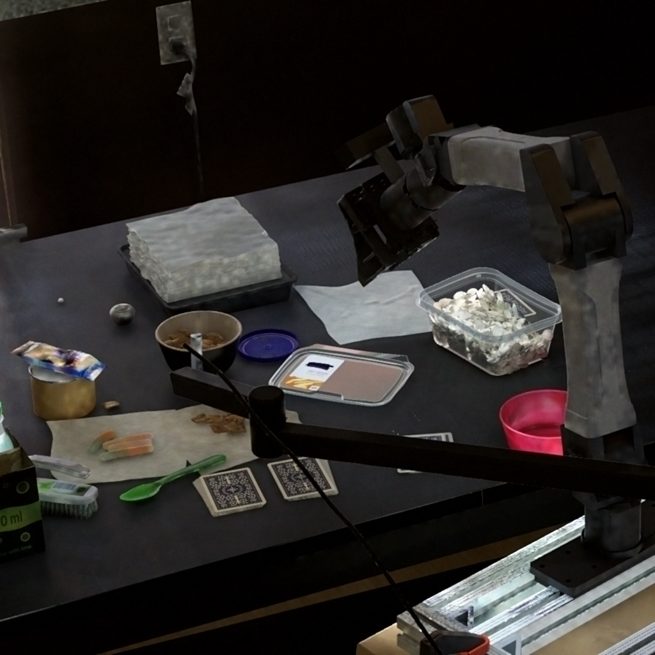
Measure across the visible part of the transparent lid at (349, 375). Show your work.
True size ≈ 17.1 cm
Edges: (280, 366), (404, 383)
Apparent size = √((404 − 280)² + (383 − 366)²) = 125 px
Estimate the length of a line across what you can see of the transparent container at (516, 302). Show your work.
True size ≈ 18.8 cm
Edges: (429, 286), (548, 352)
Apparent size = √((548 − 429)² + (352 − 286)²) = 136 px
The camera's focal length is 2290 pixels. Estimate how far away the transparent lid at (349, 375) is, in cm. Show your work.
Depth = focal length × true size ÷ apparent size = 2290 × 17.1 ÷ 125 = 313.3 cm
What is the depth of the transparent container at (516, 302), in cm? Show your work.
Depth = focal length × true size ÷ apparent size = 2290 × 18.8 ÷ 136 = 316.6 cm
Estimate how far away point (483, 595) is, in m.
2.509
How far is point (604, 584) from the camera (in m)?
2.519
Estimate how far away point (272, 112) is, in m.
4.138
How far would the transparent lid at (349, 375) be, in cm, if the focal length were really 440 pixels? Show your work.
Depth = focal length × true size ÷ apparent size = 440 × 17.1 ÷ 125 = 60.2 cm
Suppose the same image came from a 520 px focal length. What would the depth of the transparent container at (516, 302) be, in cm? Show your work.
Depth = focal length × true size ÷ apparent size = 520 × 18.8 ÷ 136 = 71.9 cm
